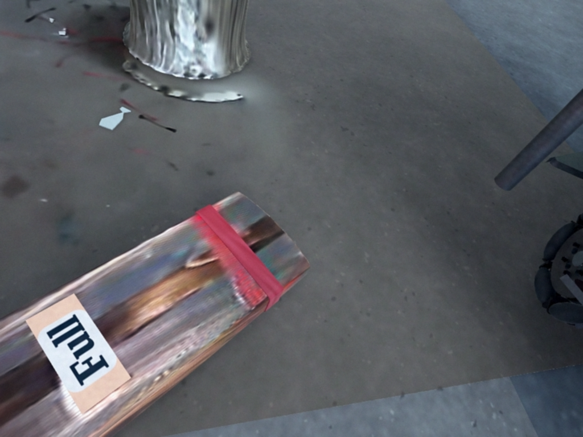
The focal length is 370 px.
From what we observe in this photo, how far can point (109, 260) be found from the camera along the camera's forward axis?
30.7cm

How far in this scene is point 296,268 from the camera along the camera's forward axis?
344 millimetres

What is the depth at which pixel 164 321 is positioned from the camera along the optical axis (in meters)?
0.287

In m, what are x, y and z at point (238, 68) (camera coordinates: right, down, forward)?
(-0.088, -0.250, 0.609)

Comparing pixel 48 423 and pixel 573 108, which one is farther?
pixel 573 108

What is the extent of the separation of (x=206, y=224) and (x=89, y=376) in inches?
6.04

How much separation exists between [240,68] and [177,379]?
1.631 feet

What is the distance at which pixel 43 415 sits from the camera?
0.771 ft

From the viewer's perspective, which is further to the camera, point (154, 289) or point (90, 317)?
point (154, 289)

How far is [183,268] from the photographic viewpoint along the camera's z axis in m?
0.316

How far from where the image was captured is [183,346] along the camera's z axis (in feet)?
0.919

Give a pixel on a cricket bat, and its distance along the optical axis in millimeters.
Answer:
[155, 332], 280 millimeters

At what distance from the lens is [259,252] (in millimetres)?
344

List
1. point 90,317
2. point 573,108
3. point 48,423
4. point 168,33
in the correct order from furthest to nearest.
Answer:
1. point 168,33
2. point 573,108
3. point 90,317
4. point 48,423

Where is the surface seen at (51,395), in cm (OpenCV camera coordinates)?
(-15.9, 11.7, 24.2)

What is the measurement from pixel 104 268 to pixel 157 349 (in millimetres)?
83

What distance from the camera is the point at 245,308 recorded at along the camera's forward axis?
31.0 cm

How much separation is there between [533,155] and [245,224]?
274 millimetres

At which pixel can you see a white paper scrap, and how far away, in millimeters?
(111, 122), 476 millimeters
